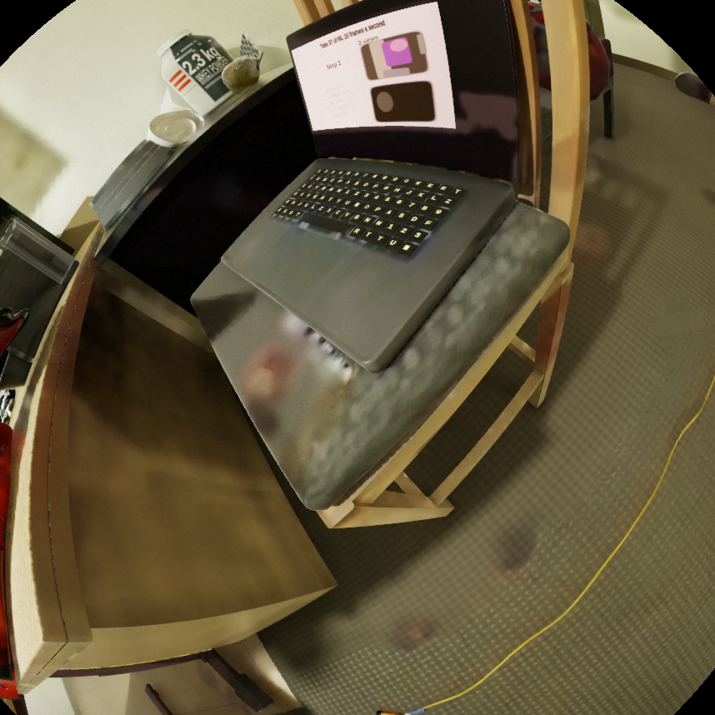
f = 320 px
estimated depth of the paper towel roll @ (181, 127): 55.4 cm.
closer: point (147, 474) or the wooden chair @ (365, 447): The wooden chair @ (365, 447).
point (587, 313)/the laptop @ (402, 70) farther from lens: Point (587, 313).
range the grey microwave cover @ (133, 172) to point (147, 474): 66.9 cm.
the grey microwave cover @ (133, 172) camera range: 49.7 cm.
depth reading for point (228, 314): 42.8 cm.
